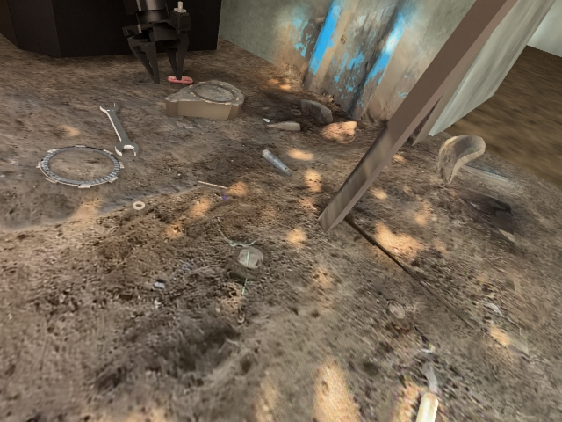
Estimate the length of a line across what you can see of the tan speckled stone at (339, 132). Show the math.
True span ≈ 8.9 cm
Endpoints: (323, 132), (355, 132)
Apparent span = 355 - 323 = 32 px
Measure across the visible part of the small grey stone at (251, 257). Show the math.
True span ≈ 3.8 cm
Endpoints: (238, 251), (261, 262)
Apparent span = √((261 - 238)² + (262 - 251)²) = 25 px
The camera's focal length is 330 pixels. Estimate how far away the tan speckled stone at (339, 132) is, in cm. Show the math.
Distance = focal length · true span / apparent span = 330 · 8.9 / 32 = 91.8 cm
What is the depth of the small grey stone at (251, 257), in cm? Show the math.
Distance = focal length · true span / apparent span = 330 · 3.8 / 25 = 50.2 cm
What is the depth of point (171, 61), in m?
0.673
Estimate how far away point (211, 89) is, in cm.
83.7
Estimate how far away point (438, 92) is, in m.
0.415
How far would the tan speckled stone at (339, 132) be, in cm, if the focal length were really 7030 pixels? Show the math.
Distance = focal length · true span / apparent span = 7030 · 8.9 / 32 = 1955.2 cm
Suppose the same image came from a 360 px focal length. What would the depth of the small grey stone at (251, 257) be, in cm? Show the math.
Distance = focal length · true span / apparent span = 360 · 3.8 / 25 = 54.7 cm
